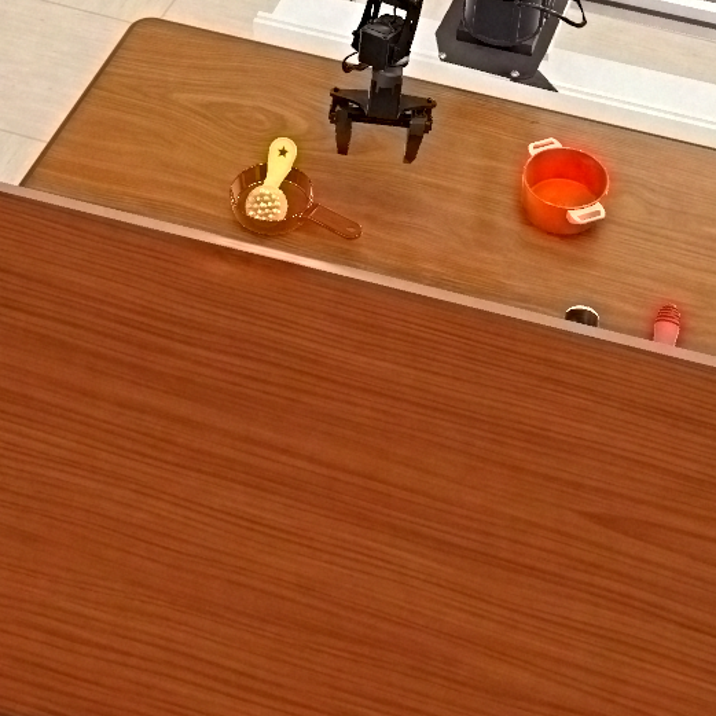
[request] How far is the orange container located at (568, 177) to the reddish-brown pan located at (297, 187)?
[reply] 28 centimeters
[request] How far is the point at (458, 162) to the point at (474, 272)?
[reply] 15 centimeters
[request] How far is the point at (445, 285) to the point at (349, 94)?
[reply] 20 centimeters
